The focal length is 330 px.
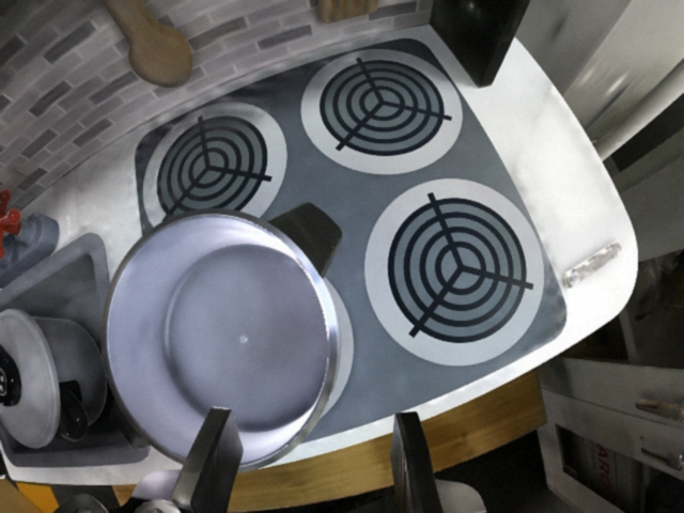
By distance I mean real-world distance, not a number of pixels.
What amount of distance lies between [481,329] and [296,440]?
0.405ft

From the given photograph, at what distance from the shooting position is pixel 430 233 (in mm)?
197

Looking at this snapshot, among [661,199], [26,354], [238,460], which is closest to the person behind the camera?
[238,460]

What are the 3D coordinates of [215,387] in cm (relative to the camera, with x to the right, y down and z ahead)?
(-7.8, 8.1, 18.4)

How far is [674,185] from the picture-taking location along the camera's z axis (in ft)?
0.903

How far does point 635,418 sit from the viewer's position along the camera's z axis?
16.39 inches

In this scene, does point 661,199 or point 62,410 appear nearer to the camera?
point 62,410

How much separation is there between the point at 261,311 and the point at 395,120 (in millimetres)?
155

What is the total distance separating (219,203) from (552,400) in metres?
0.998

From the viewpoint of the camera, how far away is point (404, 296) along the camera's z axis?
190 mm

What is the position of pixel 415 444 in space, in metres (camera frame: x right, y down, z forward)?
(0.019, 0.049, 0.075)

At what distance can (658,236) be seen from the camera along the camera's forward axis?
32.9 cm

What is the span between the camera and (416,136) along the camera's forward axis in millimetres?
211

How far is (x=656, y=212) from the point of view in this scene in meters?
0.322

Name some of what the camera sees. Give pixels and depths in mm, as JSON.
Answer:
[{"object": "grey pot", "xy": [214, 294], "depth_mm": 196}, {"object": "thin strip", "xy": [581, 268], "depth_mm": 180}, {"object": "wooden utensil", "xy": [172, 57], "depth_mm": 179}]

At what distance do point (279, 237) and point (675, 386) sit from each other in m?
0.640

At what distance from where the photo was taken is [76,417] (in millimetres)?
180

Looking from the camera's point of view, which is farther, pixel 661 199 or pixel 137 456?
pixel 661 199
